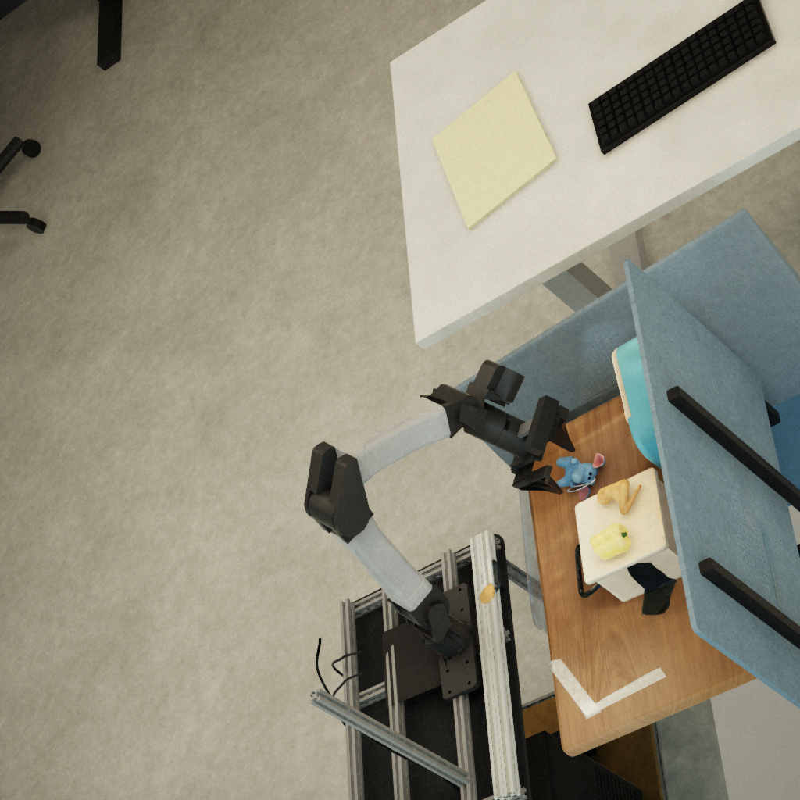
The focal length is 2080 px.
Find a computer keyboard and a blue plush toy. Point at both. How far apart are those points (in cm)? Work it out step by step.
Computer keyboard: pixel (626, 101), depth ≈ 368.1 cm
Blue plush toy: pixel (587, 470), depth ≈ 339.7 cm
Gap across the image ≈ 65.0 cm
Depth gap = 368.1 − 339.7 = 28.4 cm
Straight-line distance = √(gap across the image² + depth gap²) = √(65.0² + 28.4²) = 70.9 cm
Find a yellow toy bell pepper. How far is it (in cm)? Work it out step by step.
Position in the image: (611, 544)
Edge pixels: (593, 549), (628, 533)
Span in the image = √((628 − 593)² + (549 − 533)²) = 38 px
Physical span ≈ 5.8 cm
Distance = focal length × physical span / span in the image = 2080 × 5.8 / 38 = 317.5 cm
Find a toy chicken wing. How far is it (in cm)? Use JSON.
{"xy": [608, 491], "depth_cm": 321.0}
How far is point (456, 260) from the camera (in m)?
3.807
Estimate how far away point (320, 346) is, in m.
5.143
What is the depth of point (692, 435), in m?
3.082
